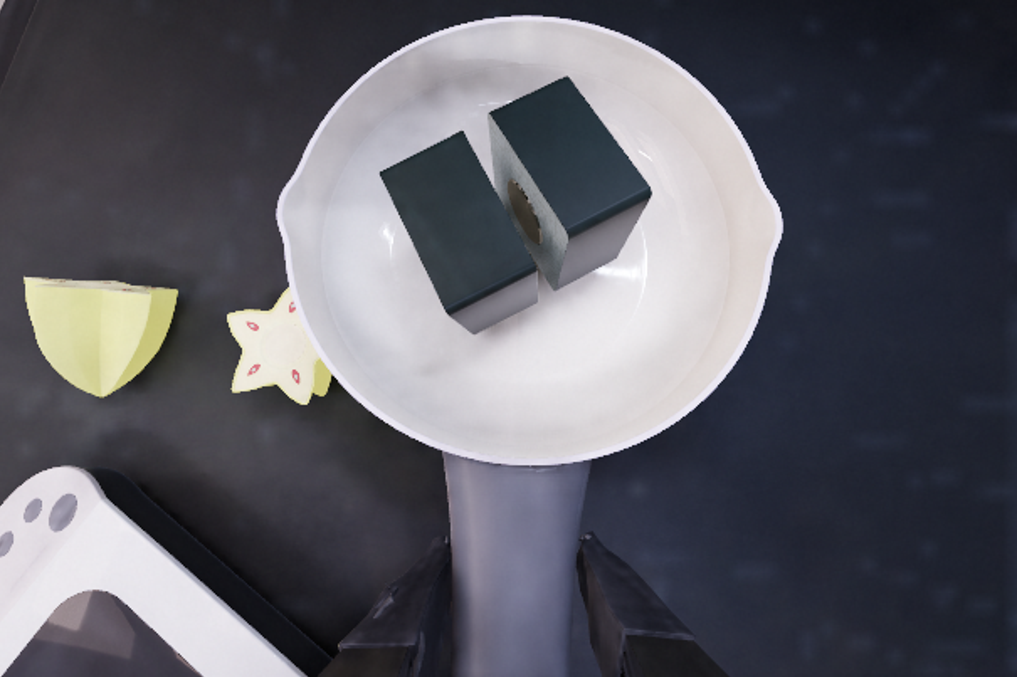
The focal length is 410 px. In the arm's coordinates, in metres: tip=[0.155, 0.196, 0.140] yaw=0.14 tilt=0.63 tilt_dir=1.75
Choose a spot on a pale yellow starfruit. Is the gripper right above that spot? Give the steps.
Pale yellow starfruit: pixel (76, 328)
Where the gripper would land: (516, 474)
Gap right in the picture ~ -0.171 m
Gap up in the picture ~ 0.058 m
Picture right, in the arm's axes = (cos(yaw), sin(yaw)) = (cos(0.14), sin(0.14)) = (0.990, 0.140)
Picture up, in the arm's axes = (-sin(yaw), cos(yaw)) = (-0.140, 0.990)
Move = gap right * picture right + gap up * picture up = -0.171 * (0.990, 0.140) + 0.058 * (-0.140, 0.990) = (-0.177, 0.033) m
Target = tip + move = (0.155, 0.196) + (-0.177, 0.033) = (-0.022, 0.229) m
Distance to move = sqrt((-0.177)**2 + 0.033**2) = 0.180 m
Lined up (within 0.02 m)? 0.180 >= 0.02, so no
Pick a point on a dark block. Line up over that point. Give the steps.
Dark block: pixel (567, 217)
Where the gripper would land: (516, 474)
Gap right in the picture ~ 0.012 m
Gap up in the picture ~ 0.070 m
Picture right, in the arm's axes = (cos(yaw), sin(yaw)) = (cos(0.14), sin(0.14)) = (0.990, 0.140)
Picture up, in the arm's axes = (-sin(yaw), cos(yaw)) = (-0.140, 0.990)
Move = gap right * picture right + gap up * picture up = 0.012 * (0.990, 0.140) + 0.070 * (-0.140, 0.990) = (0.002, 0.071) m
Target = tip + move = (0.155, 0.196) + (0.002, 0.071) = (0.157, 0.267) m
Distance to move = sqrt(0.002**2 + 0.071**2) = 0.071 m
Lined up already (within 0.02 m)? 0.071 >= 0.02, so no
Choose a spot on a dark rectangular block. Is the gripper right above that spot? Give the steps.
Dark rectangular block: pixel (427, 190)
Where the gripper would land: (516, 474)
Gap right in the picture ~ -0.018 m
Gap up in the picture ~ 0.077 m
Picture right, in the arm's axes = (cos(yaw), sin(yaw)) = (cos(0.14), sin(0.14)) = (0.990, 0.140)
Picture up, in the arm's axes = (-sin(yaw), cos(yaw)) = (-0.140, 0.990)
Move = gap right * picture right + gap up * picture up = -0.018 * (0.990, 0.140) + 0.077 * (-0.140, 0.990) = (-0.029, 0.074) m
Target = tip + move = (0.155, 0.196) + (-0.029, 0.074) = (0.126, 0.270) m
Distance to move = sqrt((-0.029)**2 + 0.074**2) = 0.079 m
Lined up (within 0.02 m)? 0.079 >= 0.02, so no
